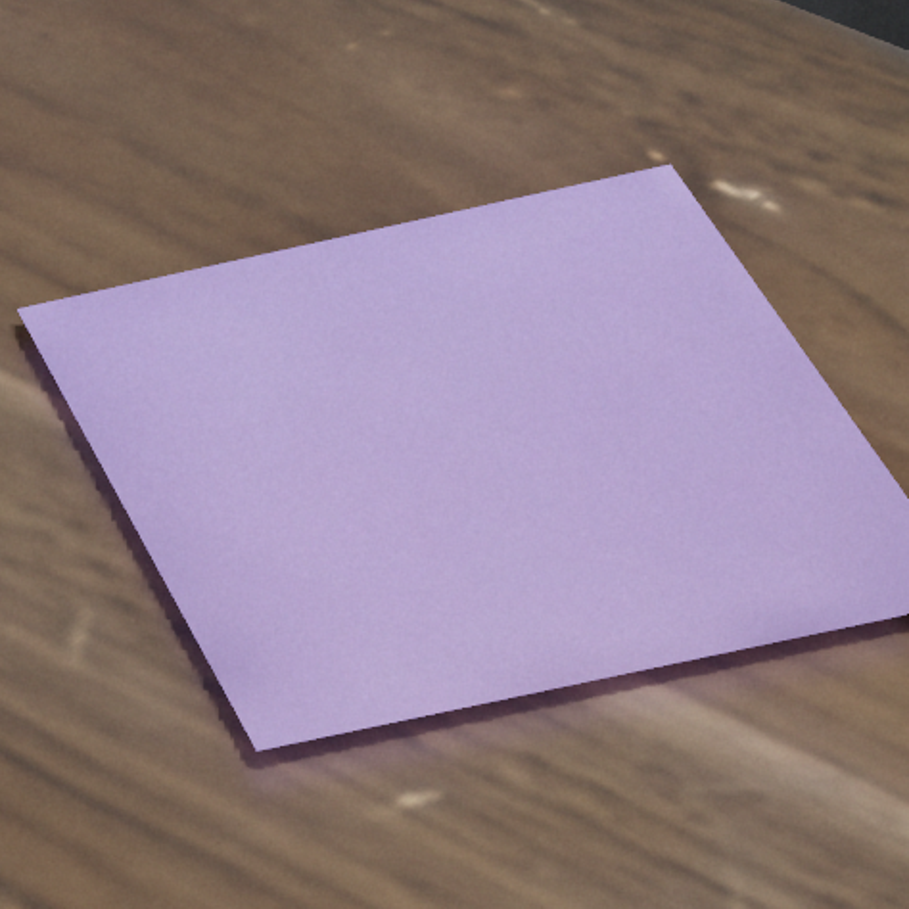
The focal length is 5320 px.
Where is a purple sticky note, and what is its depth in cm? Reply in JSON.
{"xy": [374, 470], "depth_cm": 53.5}
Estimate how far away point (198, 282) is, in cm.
56.1
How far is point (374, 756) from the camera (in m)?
0.505
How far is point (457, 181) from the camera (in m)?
0.579
